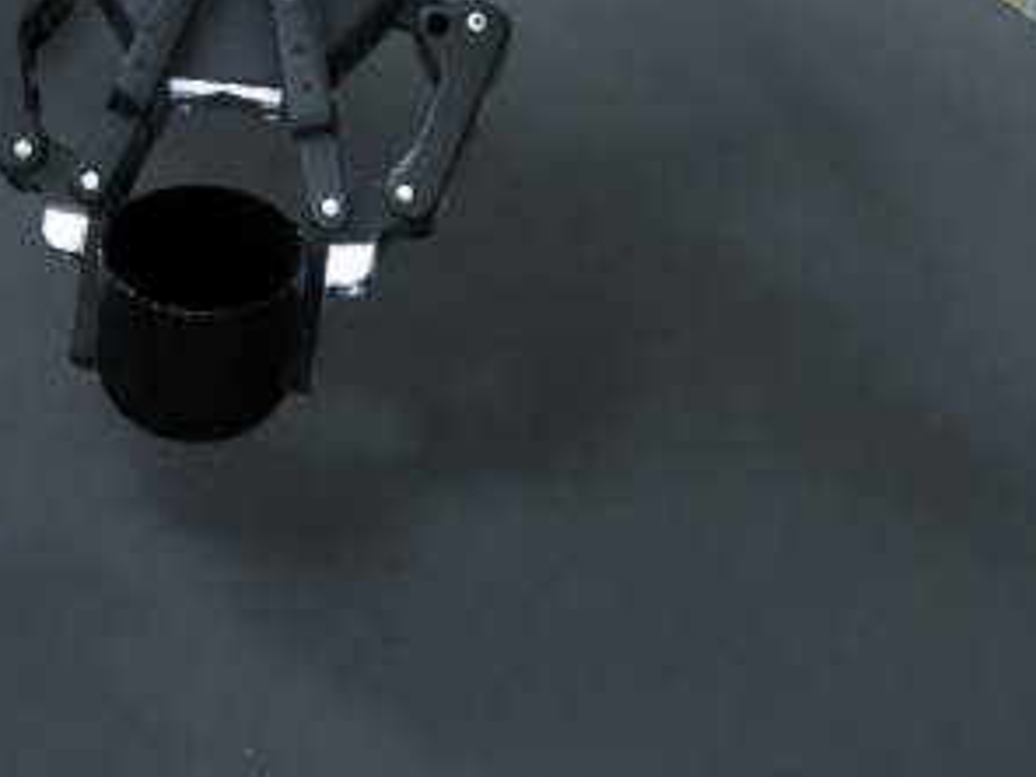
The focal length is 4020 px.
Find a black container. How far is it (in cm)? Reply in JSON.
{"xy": [211, 264], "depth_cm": 104.3}
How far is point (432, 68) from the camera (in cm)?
102.0
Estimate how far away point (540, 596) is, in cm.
102.3
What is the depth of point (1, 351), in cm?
112.2
